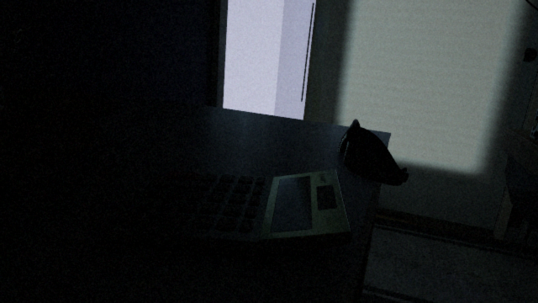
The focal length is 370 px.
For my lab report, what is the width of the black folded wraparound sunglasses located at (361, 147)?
4.0 cm
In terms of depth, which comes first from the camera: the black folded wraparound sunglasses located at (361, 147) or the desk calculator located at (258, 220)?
The desk calculator
